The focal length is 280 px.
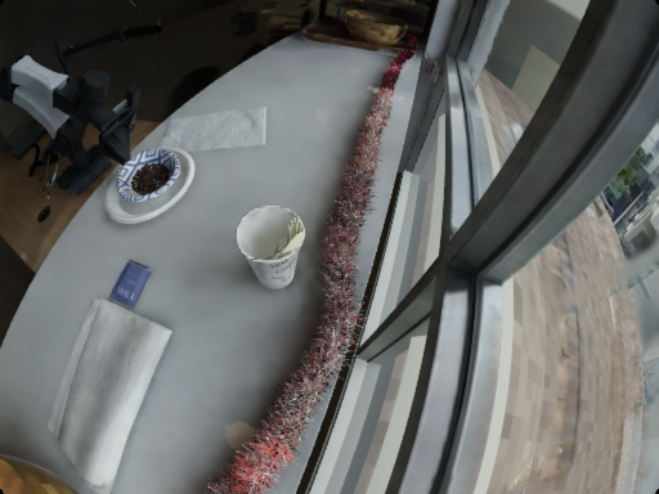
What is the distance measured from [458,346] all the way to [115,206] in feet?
2.243

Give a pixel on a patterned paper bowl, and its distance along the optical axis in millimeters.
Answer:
(162,153), 525 millimeters

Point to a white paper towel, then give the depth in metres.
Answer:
[249, 125], 0.652 metres

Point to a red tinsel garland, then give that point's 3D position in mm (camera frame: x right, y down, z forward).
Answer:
[357, 184], at (50, -112, 497)

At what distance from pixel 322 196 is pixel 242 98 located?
1.510 ft

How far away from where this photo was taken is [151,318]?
1.245 feet

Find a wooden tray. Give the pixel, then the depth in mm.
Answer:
[313, 31], 1165 mm

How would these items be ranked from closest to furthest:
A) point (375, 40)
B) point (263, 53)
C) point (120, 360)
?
point (120, 360)
point (263, 53)
point (375, 40)

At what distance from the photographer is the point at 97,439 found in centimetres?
23.1

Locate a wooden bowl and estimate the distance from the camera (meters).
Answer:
(359, 27), 1.042 meters

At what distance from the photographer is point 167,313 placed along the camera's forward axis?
1.275 feet

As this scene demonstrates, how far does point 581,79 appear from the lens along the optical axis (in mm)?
143

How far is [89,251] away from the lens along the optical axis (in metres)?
0.423

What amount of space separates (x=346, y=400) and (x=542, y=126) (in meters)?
1.100

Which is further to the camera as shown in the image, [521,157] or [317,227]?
[317,227]

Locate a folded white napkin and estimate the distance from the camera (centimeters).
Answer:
(89, 435), 23.6 centimeters

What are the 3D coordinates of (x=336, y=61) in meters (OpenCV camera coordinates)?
(0.028, -0.737, 0.948)

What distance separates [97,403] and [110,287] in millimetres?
206

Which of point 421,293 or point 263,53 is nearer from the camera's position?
point 421,293

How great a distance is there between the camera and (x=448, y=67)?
95.2cm

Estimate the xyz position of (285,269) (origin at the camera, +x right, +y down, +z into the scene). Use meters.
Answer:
(-0.059, 0.030, 0.373)

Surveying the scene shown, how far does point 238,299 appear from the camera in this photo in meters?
0.417

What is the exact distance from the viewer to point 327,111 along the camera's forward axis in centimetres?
71.9
